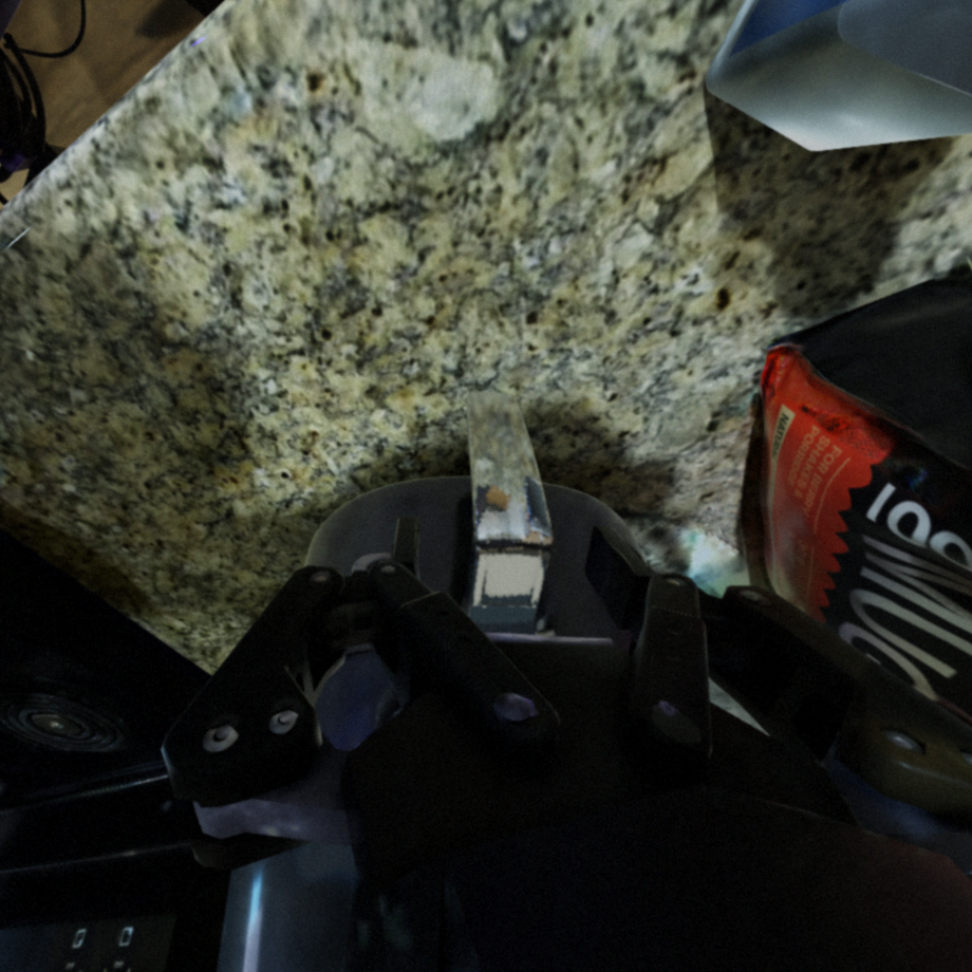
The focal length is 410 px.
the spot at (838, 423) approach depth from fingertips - 7.2cm
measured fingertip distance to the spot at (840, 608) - 25.6cm
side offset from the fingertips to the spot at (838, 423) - right by 18.9cm
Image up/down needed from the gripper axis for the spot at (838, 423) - up
